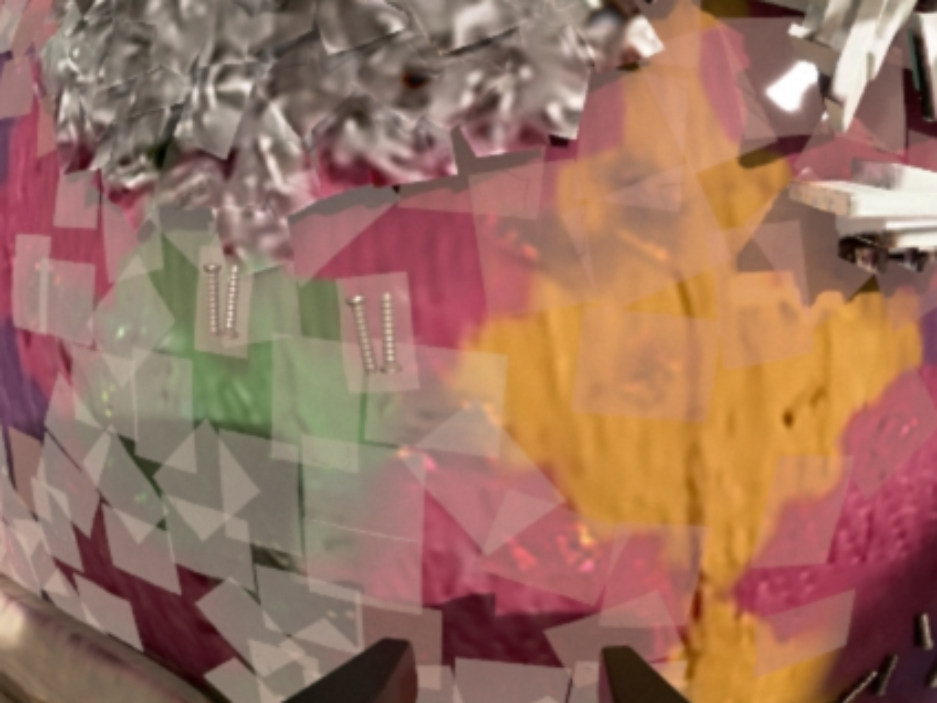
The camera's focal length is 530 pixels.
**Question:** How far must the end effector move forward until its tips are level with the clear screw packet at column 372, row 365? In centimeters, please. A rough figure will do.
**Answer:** 4

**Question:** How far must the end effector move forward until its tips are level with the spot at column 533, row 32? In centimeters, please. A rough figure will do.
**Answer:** 3

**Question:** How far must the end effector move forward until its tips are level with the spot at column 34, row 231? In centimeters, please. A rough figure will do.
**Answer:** 4

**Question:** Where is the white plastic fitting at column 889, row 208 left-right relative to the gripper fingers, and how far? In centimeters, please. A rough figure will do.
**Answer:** 7 right

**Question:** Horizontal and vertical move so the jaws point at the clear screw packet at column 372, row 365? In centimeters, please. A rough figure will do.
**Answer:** 3 left, then 4 up

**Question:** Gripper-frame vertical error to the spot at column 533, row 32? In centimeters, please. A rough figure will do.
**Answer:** 10 up

